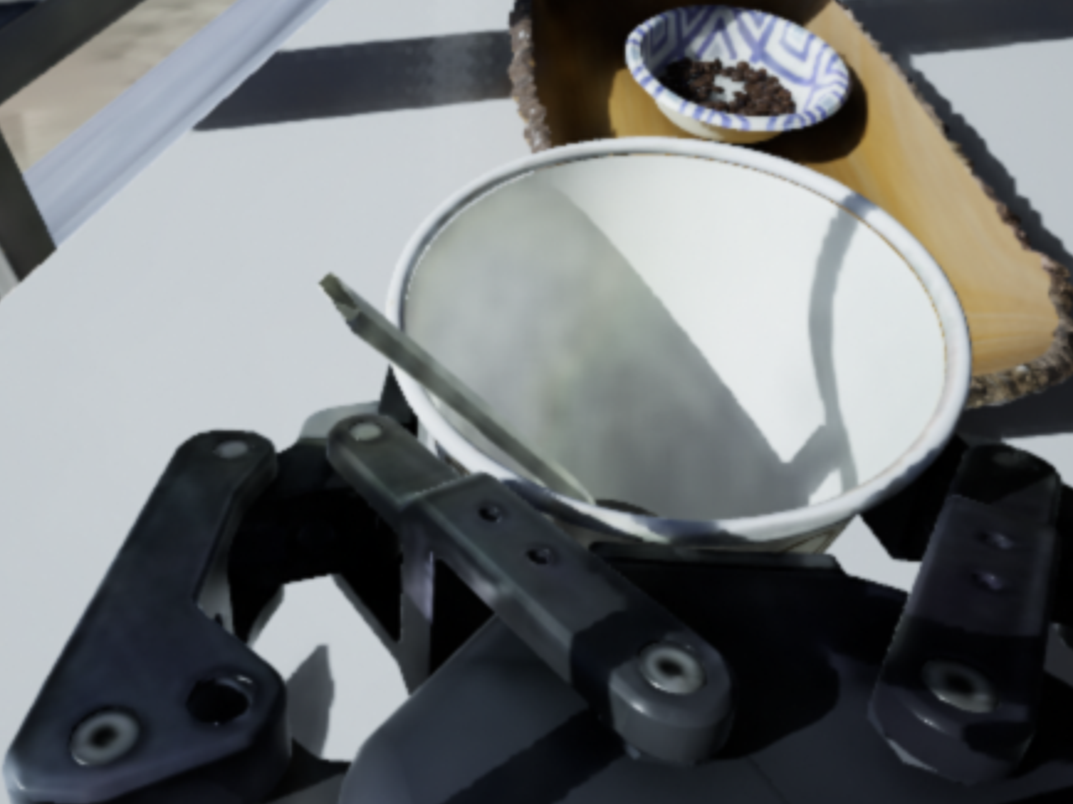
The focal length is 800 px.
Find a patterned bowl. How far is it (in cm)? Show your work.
Position in the image: (817, 77)
Edge pixels: (631, 74), (848, 74)
Span in pixels = 848 - 631 = 217 px
True span ≈ 14.8 cm
Distance from the camera = focal length · true span / span in pixels = 800 · 14.8 / 217 = 54.6 cm
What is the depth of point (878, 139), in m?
0.54
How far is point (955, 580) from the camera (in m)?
0.08
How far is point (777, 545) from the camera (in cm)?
10.8
